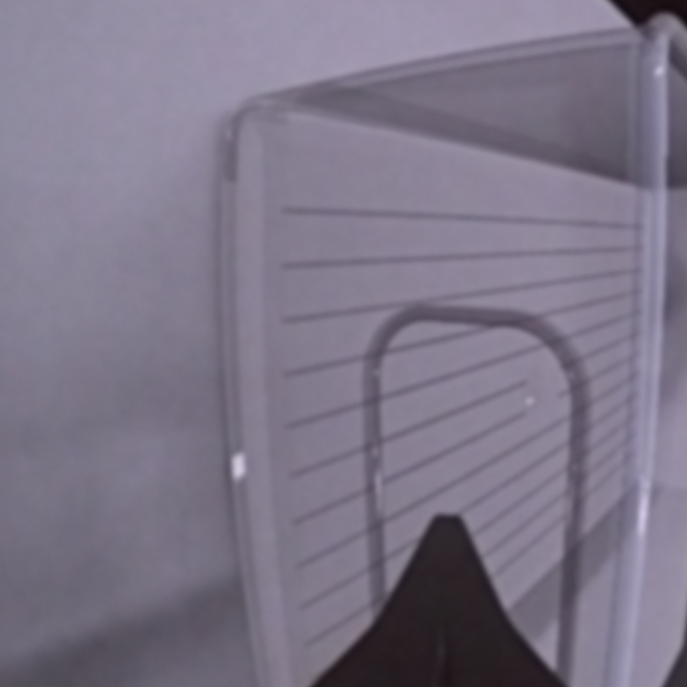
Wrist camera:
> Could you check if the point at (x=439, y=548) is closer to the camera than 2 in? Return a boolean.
false
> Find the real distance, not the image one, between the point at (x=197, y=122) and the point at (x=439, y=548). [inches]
3.1 in
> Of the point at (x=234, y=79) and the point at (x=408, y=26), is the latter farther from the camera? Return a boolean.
true
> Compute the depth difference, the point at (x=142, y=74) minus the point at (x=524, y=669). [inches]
1.6 in
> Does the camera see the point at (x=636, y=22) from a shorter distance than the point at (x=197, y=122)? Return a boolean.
false
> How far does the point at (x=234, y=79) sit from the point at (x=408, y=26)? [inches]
2.3 in
